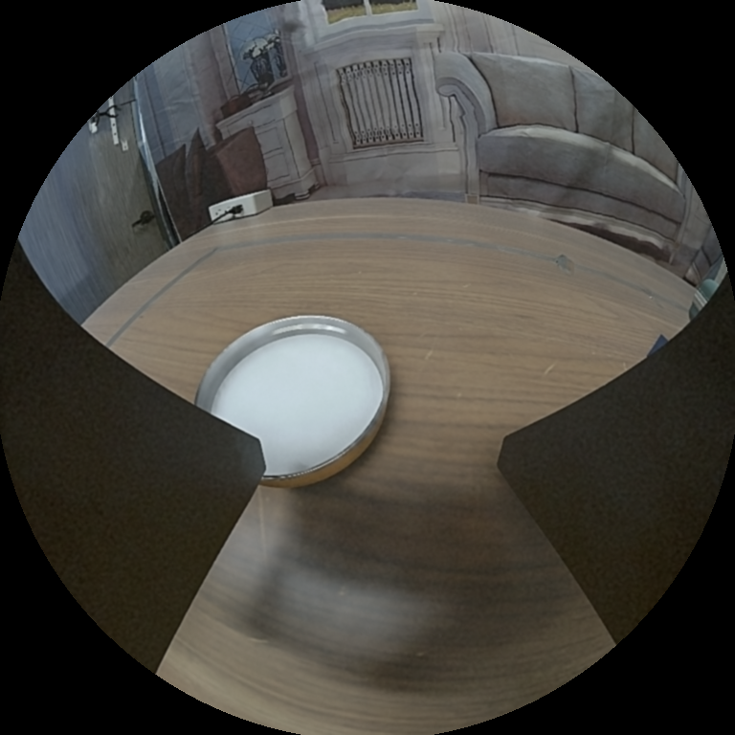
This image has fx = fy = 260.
The z-distance from the camera to the white power strip seen at (233,208) is 0.42 m.
Of the two, the spot at pixel (348,90) and the white jar lid seen at (261,377), the one nearest the camera is the white jar lid seen at (261,377).
As the crow flies, the white power strip seen at (233,208) to the white jar lid seen at (261,377) is 0.51 m.
The direct distance between the spot at pixel (616,239) and the spot at pixel (555,308) works out to 0.54 m.
In this image, the depth of the spot at pixel (319,274) is roughly 0.20 m.
